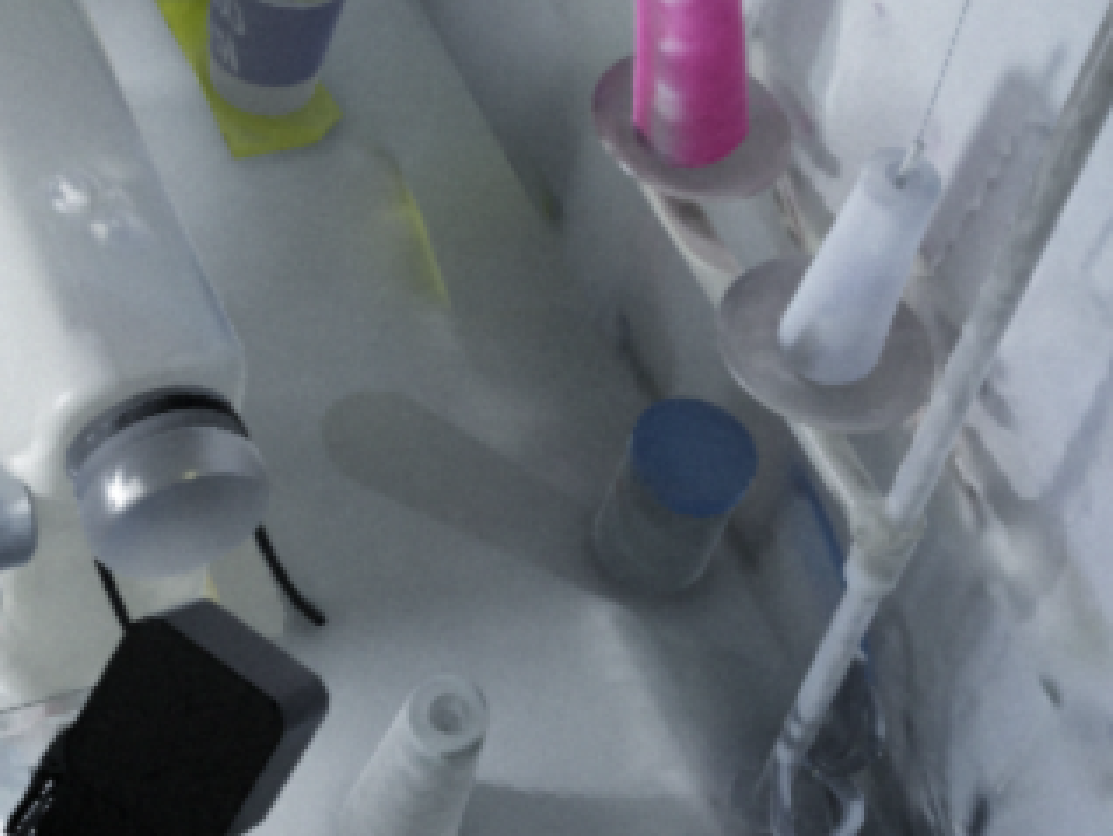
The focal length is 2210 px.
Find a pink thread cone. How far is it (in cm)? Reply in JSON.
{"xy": [687, 61], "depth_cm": 96.7}
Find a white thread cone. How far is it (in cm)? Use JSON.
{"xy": [876, 250], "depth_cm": 88.4}
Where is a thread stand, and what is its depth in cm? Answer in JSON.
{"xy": [901, 362], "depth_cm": 96.3}
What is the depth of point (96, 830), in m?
0.532
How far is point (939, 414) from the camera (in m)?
0.867
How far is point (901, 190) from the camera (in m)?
0.870
